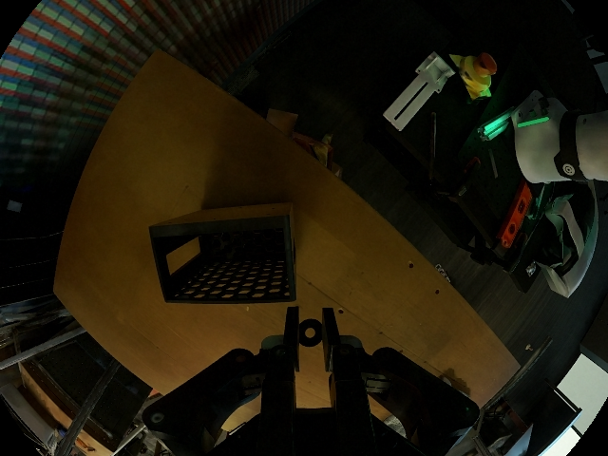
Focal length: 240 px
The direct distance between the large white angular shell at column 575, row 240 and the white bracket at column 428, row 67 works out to 52.1 cm.
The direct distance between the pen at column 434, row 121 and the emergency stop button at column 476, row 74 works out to 12.2 cm.
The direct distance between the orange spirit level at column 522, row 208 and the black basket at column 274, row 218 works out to 51.6 cm.
